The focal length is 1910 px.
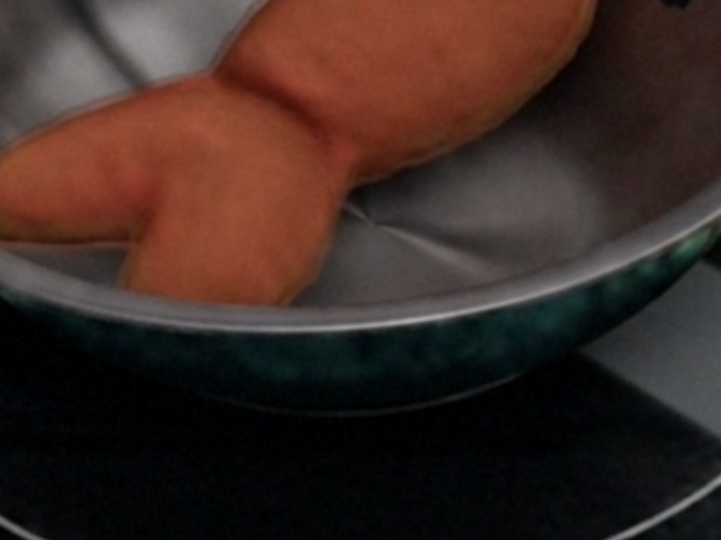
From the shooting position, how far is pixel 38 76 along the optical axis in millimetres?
217

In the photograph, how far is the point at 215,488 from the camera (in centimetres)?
18.2

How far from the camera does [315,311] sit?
156 millimetres

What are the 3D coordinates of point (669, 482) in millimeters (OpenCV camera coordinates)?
(29, 20, 179)

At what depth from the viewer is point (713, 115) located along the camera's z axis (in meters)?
0.205

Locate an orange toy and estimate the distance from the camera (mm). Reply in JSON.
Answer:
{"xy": [488, 3], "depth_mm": 200}

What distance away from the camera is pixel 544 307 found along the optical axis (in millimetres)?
164

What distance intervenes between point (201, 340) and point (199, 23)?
74 millimetres

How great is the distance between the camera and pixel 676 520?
17.5cm

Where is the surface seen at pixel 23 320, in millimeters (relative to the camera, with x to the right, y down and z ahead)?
(-35, 5, 202)

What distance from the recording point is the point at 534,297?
15.6cm

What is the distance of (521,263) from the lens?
203 millimetres
